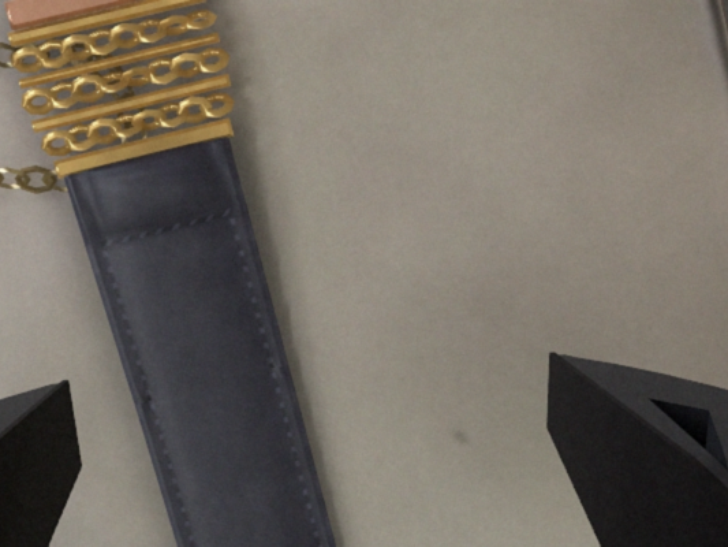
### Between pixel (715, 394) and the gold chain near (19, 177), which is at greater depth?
The gold chain near (19, 177)

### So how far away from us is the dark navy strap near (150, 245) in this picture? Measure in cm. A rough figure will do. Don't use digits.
Twenty centimetres

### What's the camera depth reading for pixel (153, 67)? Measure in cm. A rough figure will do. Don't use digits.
Twenty centimetres

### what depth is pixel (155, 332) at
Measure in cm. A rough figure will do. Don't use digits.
Twenty-one centimetres

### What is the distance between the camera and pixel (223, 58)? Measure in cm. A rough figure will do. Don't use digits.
Twenty centimetres

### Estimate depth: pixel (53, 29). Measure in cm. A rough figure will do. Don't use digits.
Twenty centimetres

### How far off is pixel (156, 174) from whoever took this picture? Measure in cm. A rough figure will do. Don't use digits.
Twenty centimetres

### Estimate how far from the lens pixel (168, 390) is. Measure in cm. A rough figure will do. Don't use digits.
Twenty-one centimetres

